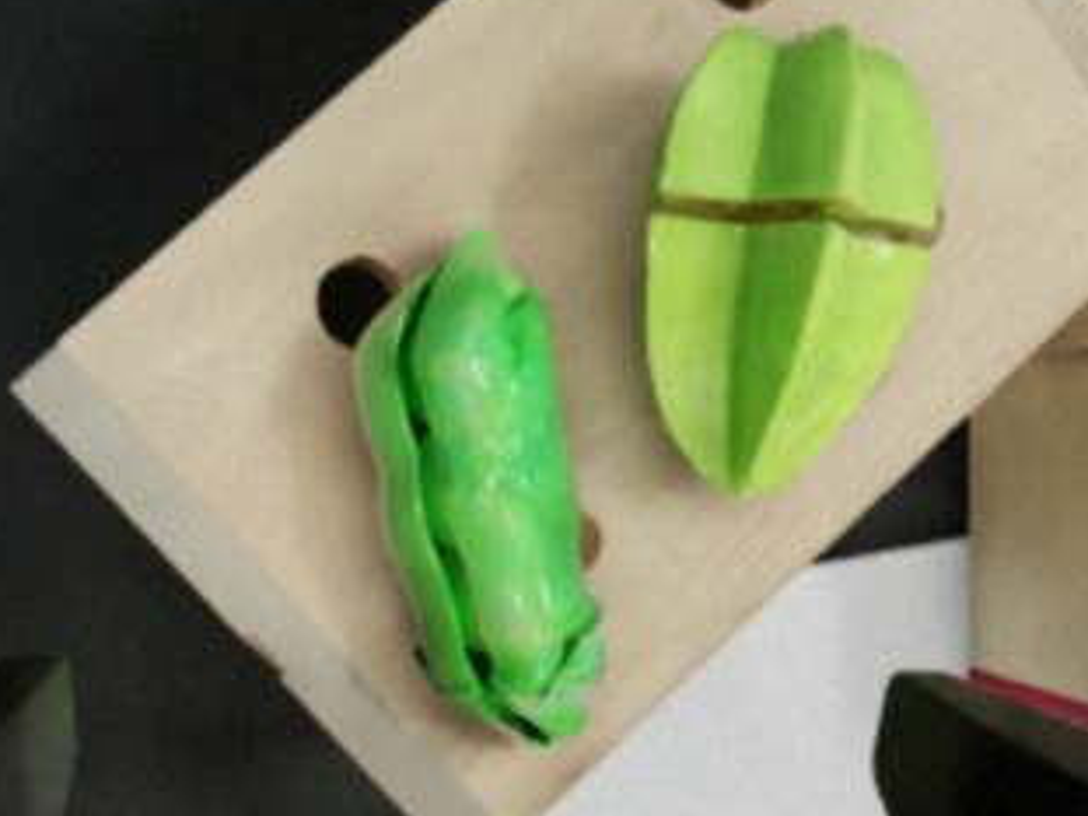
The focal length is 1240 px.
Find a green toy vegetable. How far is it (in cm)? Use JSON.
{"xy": [502, 576], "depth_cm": 20.4}
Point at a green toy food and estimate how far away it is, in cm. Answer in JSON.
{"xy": [785, 351], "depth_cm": 19.8}
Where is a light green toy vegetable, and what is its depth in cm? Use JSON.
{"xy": [778, 141], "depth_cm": 19.7}
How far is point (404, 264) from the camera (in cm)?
22.4
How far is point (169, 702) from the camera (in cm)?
35.5
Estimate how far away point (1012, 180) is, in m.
0.245
